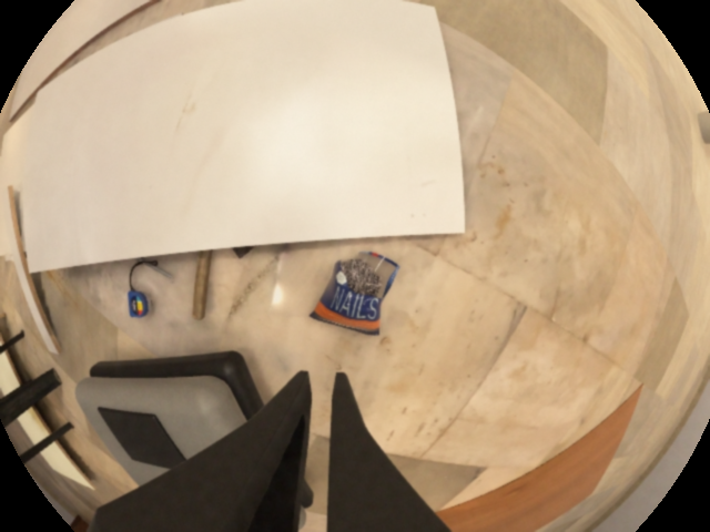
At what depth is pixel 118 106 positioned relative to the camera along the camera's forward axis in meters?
0.31

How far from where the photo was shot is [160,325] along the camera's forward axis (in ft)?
1.60

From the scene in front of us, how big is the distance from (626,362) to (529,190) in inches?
34.29

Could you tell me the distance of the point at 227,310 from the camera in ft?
1.59

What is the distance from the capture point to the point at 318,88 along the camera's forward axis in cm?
37.3

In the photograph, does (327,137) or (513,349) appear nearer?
(327,137)

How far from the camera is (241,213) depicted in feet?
1.29

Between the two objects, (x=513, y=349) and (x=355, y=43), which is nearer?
(x=355, y=43)

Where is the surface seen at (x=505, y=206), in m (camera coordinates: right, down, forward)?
(0.304, -0.120, 0.471)

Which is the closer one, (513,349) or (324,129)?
(324,129)

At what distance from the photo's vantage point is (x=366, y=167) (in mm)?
410

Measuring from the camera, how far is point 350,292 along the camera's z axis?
424 millimetres

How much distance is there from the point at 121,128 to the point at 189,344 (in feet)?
1.57

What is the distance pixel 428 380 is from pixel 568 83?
839mm

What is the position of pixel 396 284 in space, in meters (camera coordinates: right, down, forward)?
(0.077, 0.034, 0.490)

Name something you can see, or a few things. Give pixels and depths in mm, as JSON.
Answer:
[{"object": "wooden handle", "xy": [201, 302], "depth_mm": 456}, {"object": "blue tape measure", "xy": [139, 304], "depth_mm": 441}, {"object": "large white board", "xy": [265, 105], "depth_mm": 365}, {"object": "orange-brown wooden board", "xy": [543, 484], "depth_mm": 691}, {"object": "blue nail packet", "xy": [354, 305], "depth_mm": 431}]

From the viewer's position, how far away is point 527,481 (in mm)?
664

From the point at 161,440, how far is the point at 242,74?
655 millimetres
